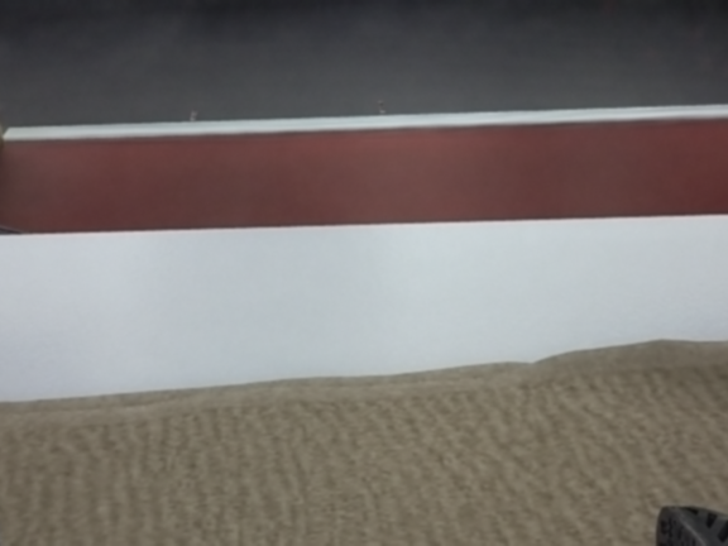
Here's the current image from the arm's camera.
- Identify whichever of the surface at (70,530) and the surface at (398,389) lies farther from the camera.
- The surface at (398,389)
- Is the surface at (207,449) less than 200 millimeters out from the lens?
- Nope
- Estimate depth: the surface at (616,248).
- ~600 millimeters
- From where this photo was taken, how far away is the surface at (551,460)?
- ~431 millimeters
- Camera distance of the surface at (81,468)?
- ~436 millimeters
